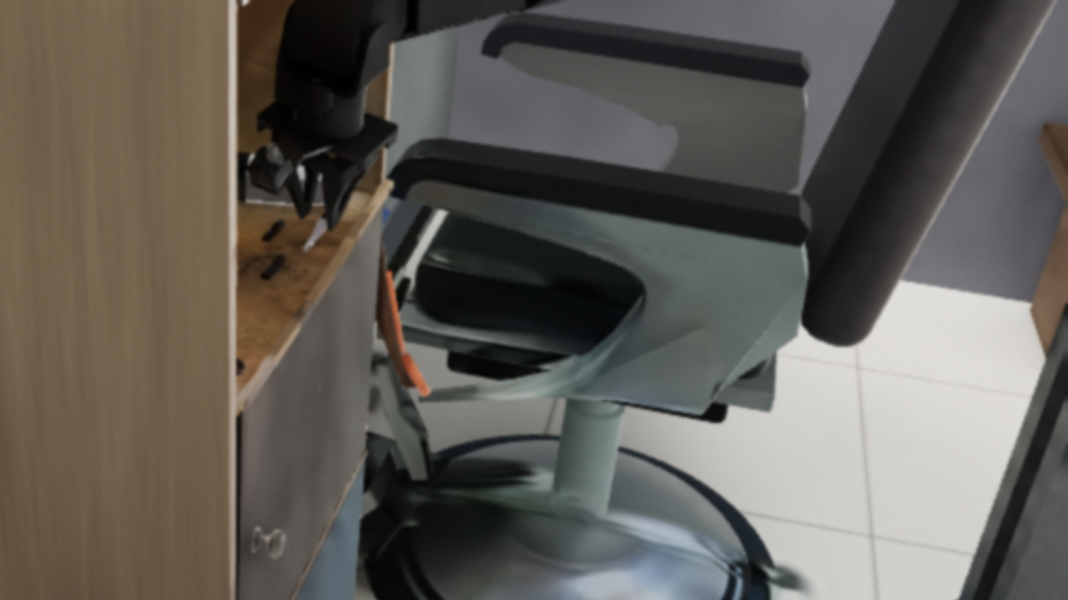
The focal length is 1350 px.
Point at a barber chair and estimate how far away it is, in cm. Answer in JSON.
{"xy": [594, 549], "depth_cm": 210.1}
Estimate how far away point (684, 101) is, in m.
2.077
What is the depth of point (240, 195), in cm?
120.6
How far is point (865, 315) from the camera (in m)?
1.657
